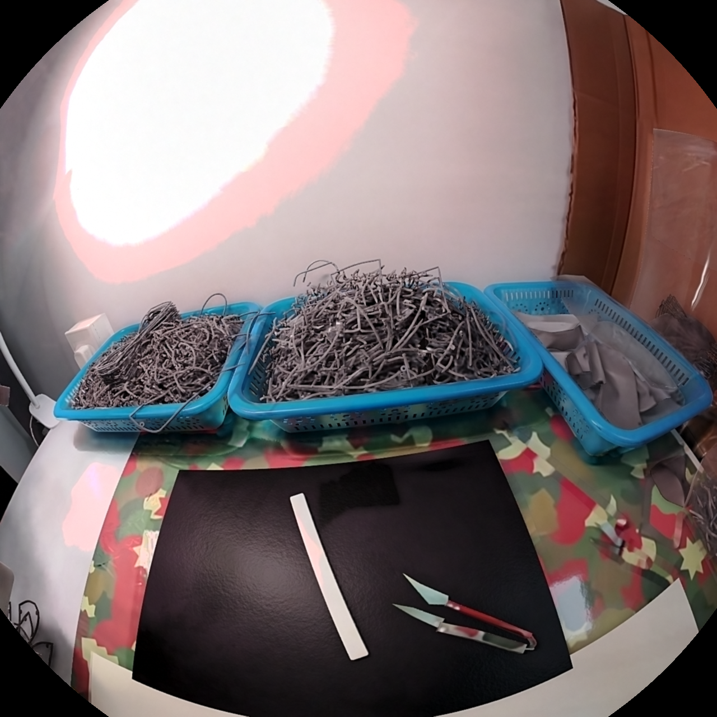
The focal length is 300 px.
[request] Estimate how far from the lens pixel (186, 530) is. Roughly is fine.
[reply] 8in
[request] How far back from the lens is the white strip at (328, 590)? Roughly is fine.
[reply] 6in
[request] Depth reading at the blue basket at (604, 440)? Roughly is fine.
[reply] 7in
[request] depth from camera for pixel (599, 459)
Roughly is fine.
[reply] 8in
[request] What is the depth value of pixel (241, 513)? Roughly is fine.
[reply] 8in
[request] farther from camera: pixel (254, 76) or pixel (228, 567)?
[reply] pixel (254, 76)
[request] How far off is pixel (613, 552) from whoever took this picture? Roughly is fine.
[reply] 5in
